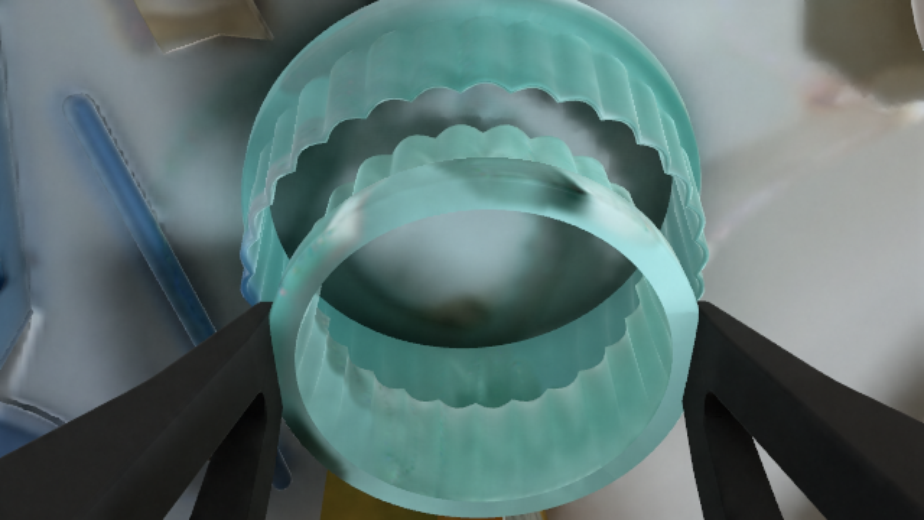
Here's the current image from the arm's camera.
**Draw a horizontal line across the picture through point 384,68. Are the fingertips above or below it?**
Below.

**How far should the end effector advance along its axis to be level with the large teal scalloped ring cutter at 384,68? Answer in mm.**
22 mm.

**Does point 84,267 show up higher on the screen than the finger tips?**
Yes.

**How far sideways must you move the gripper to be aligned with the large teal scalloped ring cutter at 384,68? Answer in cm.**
1.6 cm to the left.

